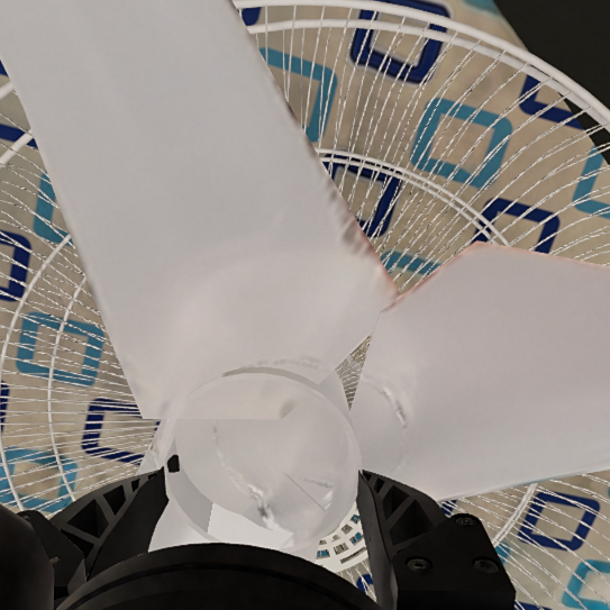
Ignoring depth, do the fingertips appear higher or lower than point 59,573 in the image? higher
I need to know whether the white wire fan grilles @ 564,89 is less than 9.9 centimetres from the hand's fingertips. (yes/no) no
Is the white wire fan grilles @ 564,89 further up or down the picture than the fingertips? up
